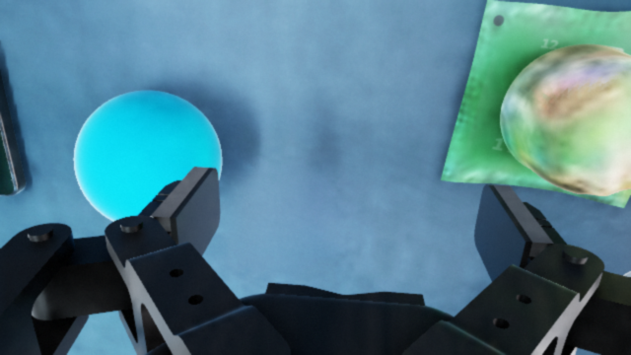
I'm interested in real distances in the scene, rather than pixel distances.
The distance from the spot at (28, 319) to the spot at (480, 298) is 0.084 m.
The distance between the camera and the spot at (615, 35) comes out to 0.199 m.
For the spot at (577, 24) versus the spot at (480, 298), the deeper object is the spot at (577, 24).
Relative to the camera, the spot at (28, 319) sits at a depth of 0.086 m.
The z-distance from the camera to the spot at (10, 161) is 0.241 m.
The camera is separated from the spot at (564, 129) by 0.170 m.
Measured from the camera, the spot at (617, 22) is 0.197 m away.
The distance separating the spot at (617, 22) and the spot at (615, 35) is roughly 0.005 m.
